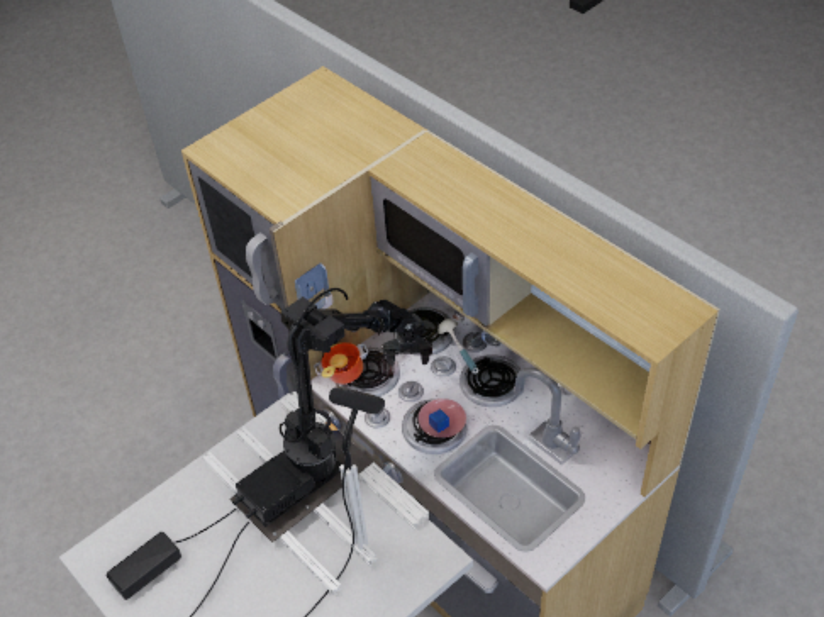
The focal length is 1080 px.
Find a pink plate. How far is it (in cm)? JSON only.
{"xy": [455, 428], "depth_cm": 218.4}
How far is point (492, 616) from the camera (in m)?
2.271
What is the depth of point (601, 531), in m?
2.033
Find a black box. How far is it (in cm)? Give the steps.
Pixel: (153, 556)
Opposite edges: (114, 587), (173, 542)
Apparent span = sqrt((173 - 114)^2 + (587 - 542)^2) = 74 px
Physical span: about 13.1 cm
Distance = focal length * physical span / apparent span = 1080 * 13.1 / 74 = 191.2 cm
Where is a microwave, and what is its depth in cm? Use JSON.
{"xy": [463, 263], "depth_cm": 194.1}
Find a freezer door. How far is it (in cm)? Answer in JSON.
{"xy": [253, 260], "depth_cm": 206.9}
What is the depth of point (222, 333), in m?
3.250
